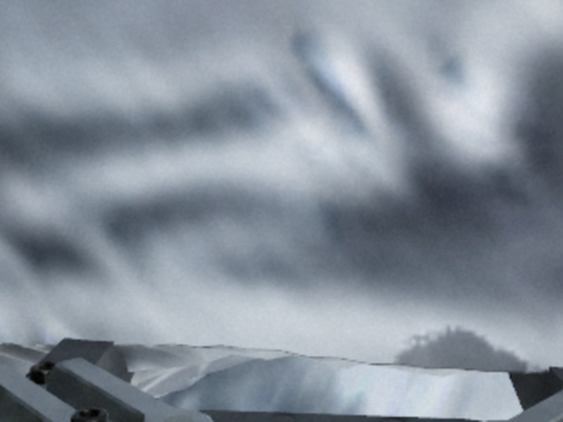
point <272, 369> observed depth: 30cm
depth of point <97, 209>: 18cm
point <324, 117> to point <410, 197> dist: 3cm
